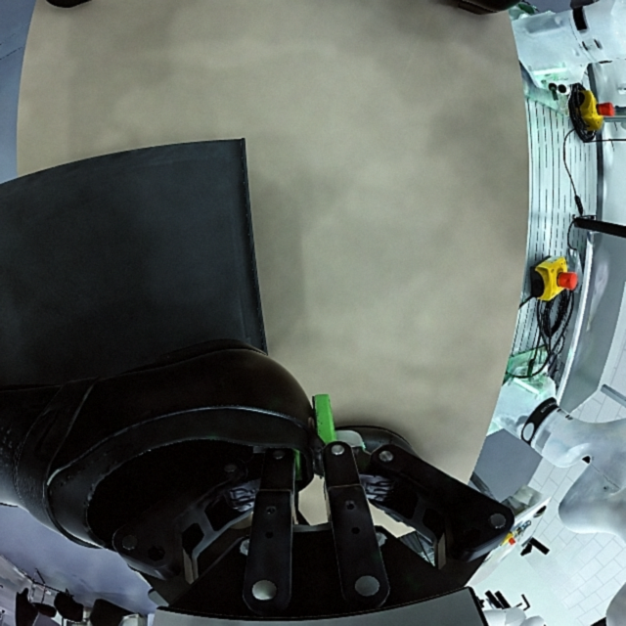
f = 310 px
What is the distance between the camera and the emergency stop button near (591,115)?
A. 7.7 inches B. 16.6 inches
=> B. 16.6 inches
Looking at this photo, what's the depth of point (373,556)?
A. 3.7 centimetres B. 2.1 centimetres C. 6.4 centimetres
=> C. 6.4 centimetres
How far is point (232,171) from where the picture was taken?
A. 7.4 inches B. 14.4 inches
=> A. 7.4 inches
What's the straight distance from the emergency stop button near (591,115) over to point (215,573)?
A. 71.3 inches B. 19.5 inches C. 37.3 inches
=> C. 37.3 inches
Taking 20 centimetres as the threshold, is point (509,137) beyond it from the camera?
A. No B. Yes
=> B. Yes
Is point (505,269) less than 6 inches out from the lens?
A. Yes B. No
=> B. No
